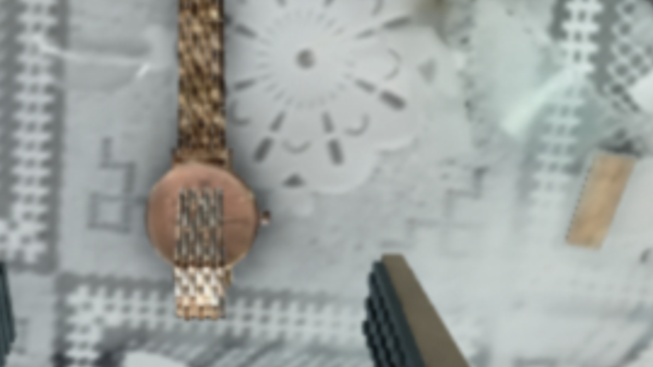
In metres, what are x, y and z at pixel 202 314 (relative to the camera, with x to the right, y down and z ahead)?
(-0.034, 0.035, 0.192)

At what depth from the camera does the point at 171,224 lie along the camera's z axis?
205mm

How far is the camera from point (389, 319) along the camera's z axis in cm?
13.8

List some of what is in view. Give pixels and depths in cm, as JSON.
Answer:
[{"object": "gold watch", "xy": [202, 219], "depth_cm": 18.6}, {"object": "short tape strip", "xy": [608, 181], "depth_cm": 23.0}]

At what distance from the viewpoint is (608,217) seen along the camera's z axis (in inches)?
9.15

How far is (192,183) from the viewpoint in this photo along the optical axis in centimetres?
20.3

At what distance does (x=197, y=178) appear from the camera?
20.3cm

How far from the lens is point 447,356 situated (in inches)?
4.90

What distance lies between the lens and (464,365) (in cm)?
12.3

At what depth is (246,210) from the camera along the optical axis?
207mm

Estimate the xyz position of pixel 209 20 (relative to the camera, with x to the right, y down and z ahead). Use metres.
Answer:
(-0.033, -0.045, 0.197)
